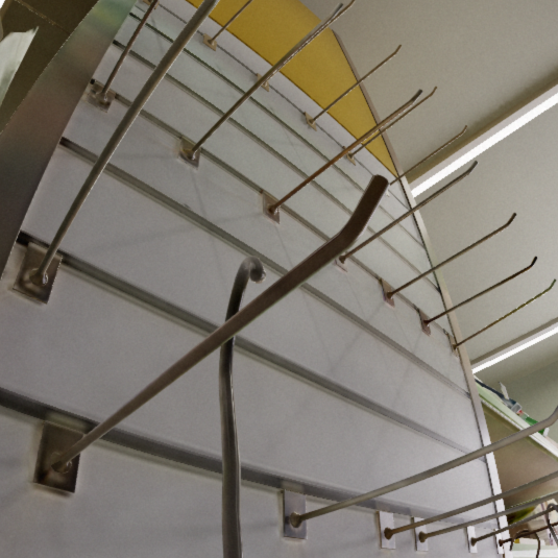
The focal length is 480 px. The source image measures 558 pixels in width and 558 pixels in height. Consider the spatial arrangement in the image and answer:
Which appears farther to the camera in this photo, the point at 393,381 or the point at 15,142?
the point at 393,381

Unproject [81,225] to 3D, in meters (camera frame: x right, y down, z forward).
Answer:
(-0.127, -0.037, 0.297)

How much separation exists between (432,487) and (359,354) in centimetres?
16.4

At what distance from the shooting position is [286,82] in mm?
803

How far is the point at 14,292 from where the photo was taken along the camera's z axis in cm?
23.4

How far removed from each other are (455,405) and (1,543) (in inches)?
22.96

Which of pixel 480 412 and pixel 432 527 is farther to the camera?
pixel 480 412

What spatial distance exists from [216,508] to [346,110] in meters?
0.919

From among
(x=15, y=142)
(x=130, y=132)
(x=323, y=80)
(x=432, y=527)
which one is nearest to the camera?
(x=15, y=142)

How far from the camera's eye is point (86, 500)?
8.01 inches

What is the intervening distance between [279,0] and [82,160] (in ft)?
3.853

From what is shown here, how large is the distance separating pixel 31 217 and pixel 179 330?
12.1cm

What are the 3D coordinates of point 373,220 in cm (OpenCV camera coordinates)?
(14.5, -9.1, 73.3)

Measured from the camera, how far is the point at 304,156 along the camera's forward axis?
65.6cm

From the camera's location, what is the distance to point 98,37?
0.432m

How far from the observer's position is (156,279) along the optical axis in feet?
1.060

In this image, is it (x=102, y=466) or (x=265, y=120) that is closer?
(x=102, y=466)

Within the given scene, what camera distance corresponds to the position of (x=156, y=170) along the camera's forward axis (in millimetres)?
390

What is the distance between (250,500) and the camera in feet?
0.917

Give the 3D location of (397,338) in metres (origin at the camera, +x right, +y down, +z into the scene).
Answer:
(0.145, 0.070, 0.573)

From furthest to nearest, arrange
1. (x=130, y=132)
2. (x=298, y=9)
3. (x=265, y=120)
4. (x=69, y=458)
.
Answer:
(x=298, y=9)
(x=265, y=120)
(x=130, y=132)
(x=69, y=458)

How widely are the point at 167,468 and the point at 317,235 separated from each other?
13.97 inches

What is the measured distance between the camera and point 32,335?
0.756 feet
